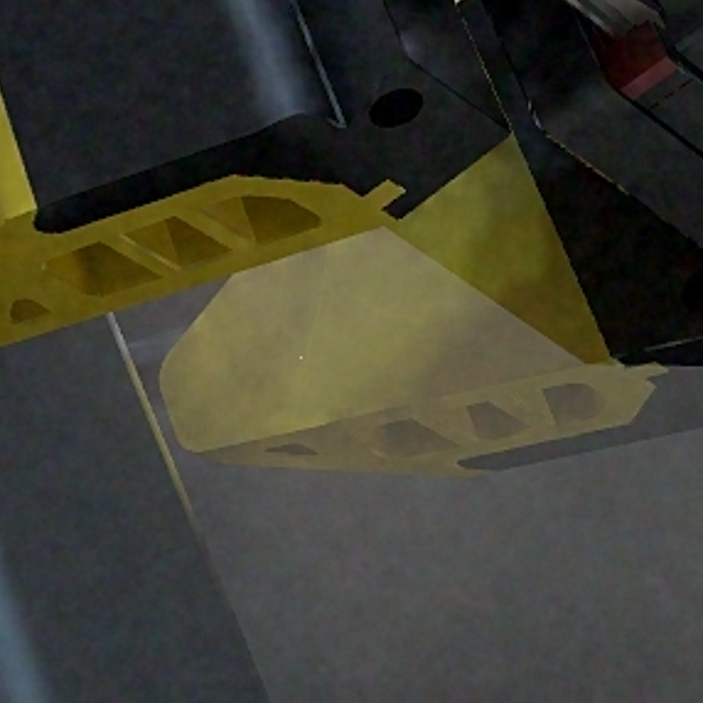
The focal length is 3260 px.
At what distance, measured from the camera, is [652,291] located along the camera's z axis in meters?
0.38

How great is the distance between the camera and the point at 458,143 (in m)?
0.34

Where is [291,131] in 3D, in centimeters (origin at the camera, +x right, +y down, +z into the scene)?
(-0.6, -2.2, 33.1)

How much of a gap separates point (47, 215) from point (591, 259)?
7.4 centimetres

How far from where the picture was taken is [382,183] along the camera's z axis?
1.124 ft

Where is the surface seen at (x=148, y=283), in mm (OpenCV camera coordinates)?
(-23, -8, 364)

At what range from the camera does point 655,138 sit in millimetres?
343

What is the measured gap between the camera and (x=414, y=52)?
0.33m

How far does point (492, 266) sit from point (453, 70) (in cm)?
6.2

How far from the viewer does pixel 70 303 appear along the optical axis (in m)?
0.37

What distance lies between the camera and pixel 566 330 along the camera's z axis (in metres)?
0.39

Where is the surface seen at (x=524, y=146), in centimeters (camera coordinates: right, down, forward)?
(2.1, -2.5, 40.1)

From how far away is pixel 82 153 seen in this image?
345 mm

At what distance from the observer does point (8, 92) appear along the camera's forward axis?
13.99 inches
